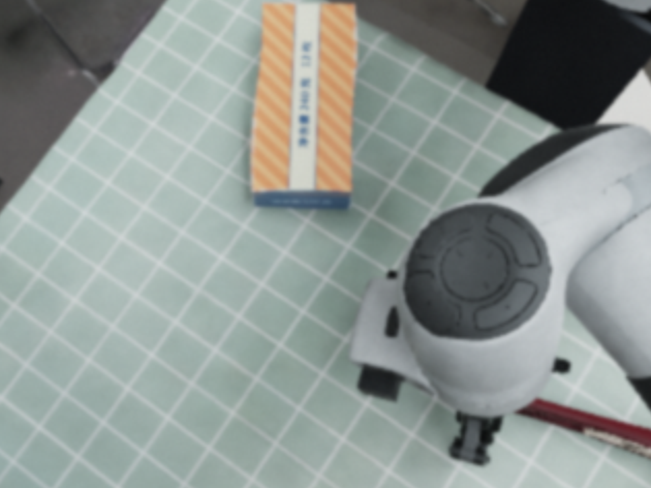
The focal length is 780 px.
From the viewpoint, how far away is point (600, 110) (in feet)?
3.243

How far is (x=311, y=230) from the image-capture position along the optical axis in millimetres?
763

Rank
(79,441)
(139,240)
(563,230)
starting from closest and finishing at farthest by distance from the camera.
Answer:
1. (563,230)
2. (79,441)
3. (139,240)

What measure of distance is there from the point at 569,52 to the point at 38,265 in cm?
62.9

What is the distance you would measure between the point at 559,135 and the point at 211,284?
377mm

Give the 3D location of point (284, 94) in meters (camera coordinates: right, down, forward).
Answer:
(-0.040, -0.142, 0.748)

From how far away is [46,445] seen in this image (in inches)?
27.17

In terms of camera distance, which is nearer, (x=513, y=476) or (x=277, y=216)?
(x=513, y=476)

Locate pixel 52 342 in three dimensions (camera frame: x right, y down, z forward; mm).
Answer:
(-259, 93, 717)

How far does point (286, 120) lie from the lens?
29.15 inches

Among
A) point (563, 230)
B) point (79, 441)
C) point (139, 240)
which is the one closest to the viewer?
point (563, 230)

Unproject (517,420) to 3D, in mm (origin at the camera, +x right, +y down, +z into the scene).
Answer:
(166, 155, 718)

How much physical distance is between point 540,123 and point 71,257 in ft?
1.561

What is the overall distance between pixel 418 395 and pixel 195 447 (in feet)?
0.676

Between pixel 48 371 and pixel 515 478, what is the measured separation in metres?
0.430

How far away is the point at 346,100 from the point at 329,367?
25.0cm

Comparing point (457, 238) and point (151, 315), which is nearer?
point (457, 238)

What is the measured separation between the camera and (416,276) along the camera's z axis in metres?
0.407

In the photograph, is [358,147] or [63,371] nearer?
[63,371]

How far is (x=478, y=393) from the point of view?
485 mm

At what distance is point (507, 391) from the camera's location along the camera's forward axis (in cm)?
48.4

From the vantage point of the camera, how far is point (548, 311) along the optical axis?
1.286 ft

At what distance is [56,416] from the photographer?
698 mm
